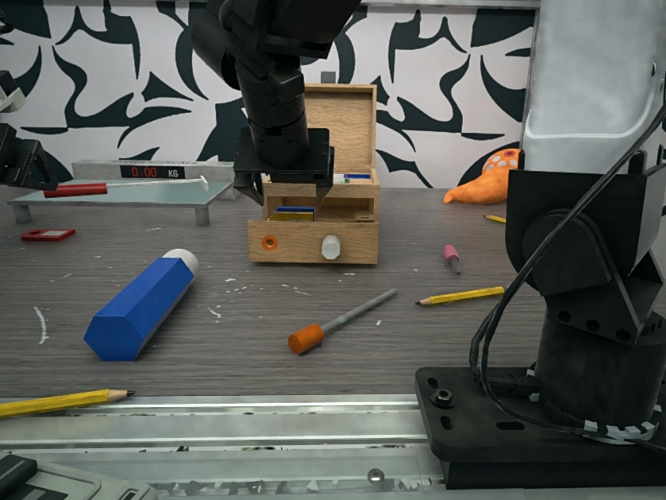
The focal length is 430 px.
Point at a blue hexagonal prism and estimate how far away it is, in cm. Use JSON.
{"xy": [149, 291], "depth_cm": 36.2}
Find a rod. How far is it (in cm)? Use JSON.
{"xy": [313, 336], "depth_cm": 34.9}
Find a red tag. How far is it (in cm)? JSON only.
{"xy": [53, 233], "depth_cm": 60.2}
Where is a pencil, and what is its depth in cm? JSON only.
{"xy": [9, 411], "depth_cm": 27.2}
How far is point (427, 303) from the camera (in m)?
0.427
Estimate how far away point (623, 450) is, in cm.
22.4
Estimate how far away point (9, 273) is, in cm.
48.7
